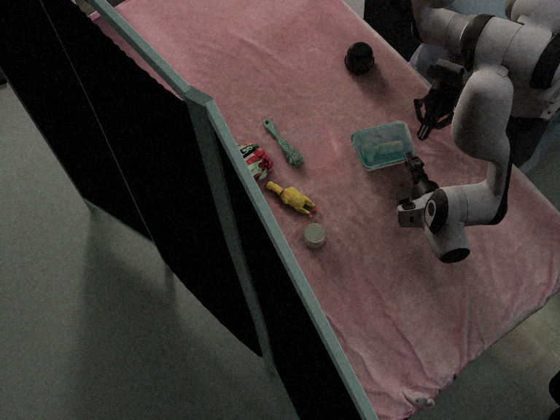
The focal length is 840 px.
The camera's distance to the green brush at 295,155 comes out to 2.22 m.
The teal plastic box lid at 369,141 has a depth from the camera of 2.20 m.
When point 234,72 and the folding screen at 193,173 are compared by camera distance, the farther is point 234,72.
